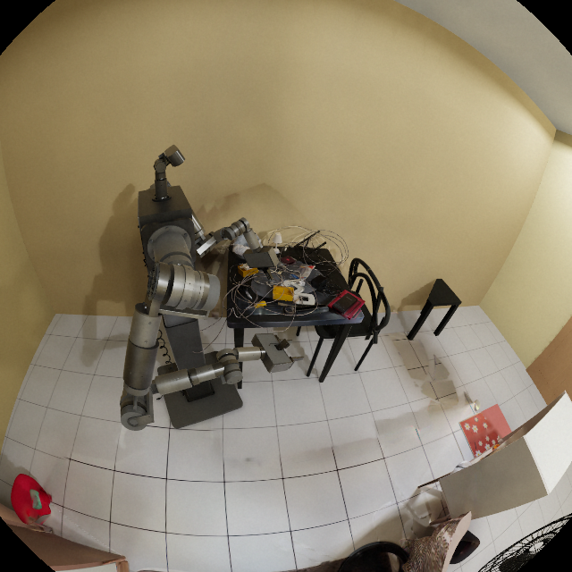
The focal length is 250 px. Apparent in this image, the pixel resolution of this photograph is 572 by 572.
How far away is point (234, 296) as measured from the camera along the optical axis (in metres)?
1.23

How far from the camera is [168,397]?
141.9 cm

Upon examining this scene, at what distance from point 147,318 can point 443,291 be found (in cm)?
234.1

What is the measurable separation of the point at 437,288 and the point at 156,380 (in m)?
2.30

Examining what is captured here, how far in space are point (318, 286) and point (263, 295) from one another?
0.31 metres

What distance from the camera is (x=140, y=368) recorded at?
0.52 m

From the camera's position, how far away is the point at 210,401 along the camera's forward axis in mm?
1459

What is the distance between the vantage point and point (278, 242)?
62.11 inches

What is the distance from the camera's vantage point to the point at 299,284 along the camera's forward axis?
1386mm

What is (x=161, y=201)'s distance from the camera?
2.415 feet

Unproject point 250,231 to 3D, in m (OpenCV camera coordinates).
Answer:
(-0.152, -0.237, 1.066)

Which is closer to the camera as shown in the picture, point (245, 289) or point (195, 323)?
point (195, 323)

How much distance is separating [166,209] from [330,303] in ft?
2.98

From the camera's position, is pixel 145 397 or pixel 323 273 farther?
pixel 323 273

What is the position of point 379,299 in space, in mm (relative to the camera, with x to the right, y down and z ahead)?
(551, 82, 1424)

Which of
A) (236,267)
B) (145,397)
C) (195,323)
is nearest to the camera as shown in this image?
(145,397)

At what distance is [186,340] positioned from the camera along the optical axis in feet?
3.67
